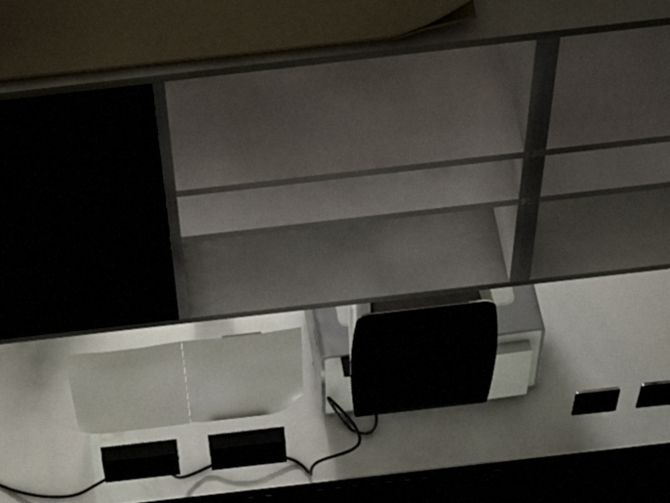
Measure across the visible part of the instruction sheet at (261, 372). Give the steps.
Real size: about 21.2 cm
Opposite edges: (186, 382), (302, 368)
Size in pixels = sqrt((302 - 186)^2 + (382 - 368)^2) = 117 px
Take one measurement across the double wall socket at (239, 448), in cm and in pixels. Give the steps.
Real size: about 14.4 cm
Opposite edges: (209, 452), (285, 443)
Size in pixels = sqrt((285 - 209)^2 + (452 - 443)^2) = 77 px
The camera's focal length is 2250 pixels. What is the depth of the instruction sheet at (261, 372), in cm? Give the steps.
Depth = focal length * real size / size in pixels = 2250 * 21.2 / 117 = 407.7 cm
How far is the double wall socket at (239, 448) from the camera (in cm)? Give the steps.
Depth = focal length * real size / size in pixels = 2250 * 14.4 / 77 = 420.8 cm
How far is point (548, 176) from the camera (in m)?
3.71
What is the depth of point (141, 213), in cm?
362.1
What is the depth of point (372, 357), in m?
4.07
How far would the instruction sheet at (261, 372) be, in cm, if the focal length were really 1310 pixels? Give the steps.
Depth = focal length * real size / size in pixels = 1310 * 21.2 / 117 = 237.4 cm
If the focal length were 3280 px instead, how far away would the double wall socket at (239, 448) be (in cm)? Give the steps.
Depth = focal length * real size / size in pixels = 3280 * 14.4 / 77 = 613.4 cm
